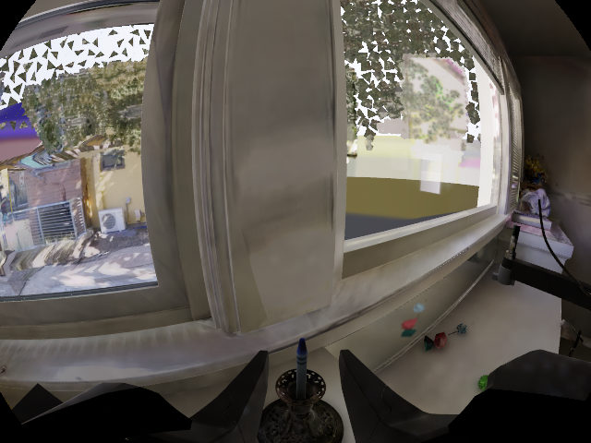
[request] Report the depth value at the point at (155, 219). I need it in millimetres. Use a full sentence.
[reply] From the lens, the point at (155, 219) is about 224 mm away.
[request] In this picture, how far from the camera is the blue crayon @ (303, 379)? I need it in millimetres. Use a full sentence.
[reply] The picture puts the blue crayon @ (303, 379) at a depth of 154 mm.
[request] Is the point at (515, 322) more than 1000 mm from where the picture was taken?
[reply] no
[request] What's the z-distance of the point at (427, 269) from the camera? I need it in millimetres. Tell me briefly.
[reply] The depth of the point at (427, 269) is 395 mm.
